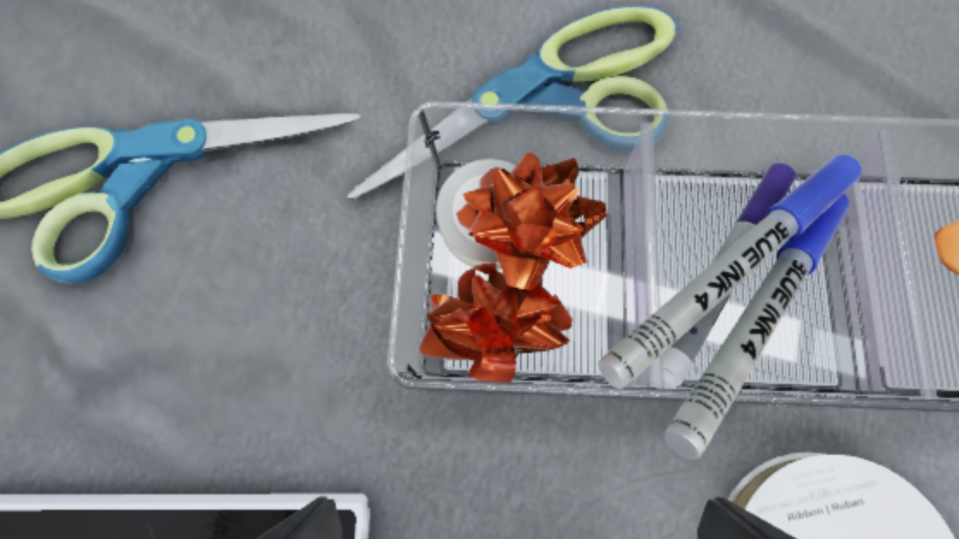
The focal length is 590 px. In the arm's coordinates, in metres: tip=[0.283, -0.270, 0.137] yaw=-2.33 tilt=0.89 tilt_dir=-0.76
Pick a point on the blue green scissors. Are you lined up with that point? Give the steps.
Blue green scissors: pixel (164, 145)
Where the gripper would land if it went straight down: (505, 454)
Error right in the picture: about -0.183 m
Error up in the picture: about 0.156 m
Picture right, in the arm's axes = (cos(yaw), sin(yaw)) = (cos(-2.33), sin(-2.33)) = (-0.688, -0.725)
Picture up, in the arm's axes = (-sin(yaw), cos(yaw)) = (0.725, -0.688)
Move = error right * picture right + error up * picture up = -0.183 * (-0.688, -0.725) + 0.156 * (0.725, -0.688) = (0.239, 0.025) m
Goal = tip + move = (0.283, -0.270) + (0.239, 0.025) = (0.522, -0.245) m
Length of the move = sqrt(0.239^2 + 0.025^2) = 0.240 m
Lined up (within 0.02 m)? 0.240 >= 0.02, so no
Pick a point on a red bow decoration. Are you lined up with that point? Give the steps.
Red bow decoration: pixel (470, 326)
Where the gripper would land if it went straight down: (505, 454)
Error right in the picture: about -0.016 m
Error up in the picture: about 0.054 m
Picture right, in the arm's axes = (cos(yaw), sin(yaw)) = (cos(-2.33), sin(-2.33)) = (-0.688, -0.725)
Picture up, in the arm's axes = (-sin(yaw), cos(yaw)) = (0.725, -0.688)
Move = error right * picture right + error up * picture up = -0.016 * (-0.688, -0.725) + 0.054 * (0.725, -0.688) = (0.050, -0.026) m
Goal = tip + move = (0.283, -0.270) + (0.050, -0.026) = (0.333, -0.296) m
Length of the move = sqrt(0.050^2 + (-0.026)^2) = 0.056 m
Lined up (within 0.02 m)? 0.056 >= 0.02, so no
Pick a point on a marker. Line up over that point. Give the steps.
Marker: pixel (711, 283)
Where the gripper would land if it went straight down: (505, 454)
Error right in the picture: about 0.085 m
Error up in the picture: about 0.071 m
Picture right, in the arm's axes = (cos(yaw), sin(yaw)) = (cos(-2.33), sin(-2.33)) = (-0.688, -0.725)
Picture up, in the arm's axes = (-sin(yaw), cos(yaw)) = (0.725, -0.688)
Move = error right * picture right + error up * picture up = 0.085 * (-0.688, -0.725) + 0.071 * (0.725, -0.688) = (-0.007, -0.110) m
Goal = tip + move = (0.283, -0.270) + (-0.007, -0.110) = (0.276, -0.380) m
Length of the move = sqrt((-0.007)^2 + (-0.110)^2) = 0.110 m
Lined up before the move (within 0.02 m)? 0.110 >= 0.02, so no
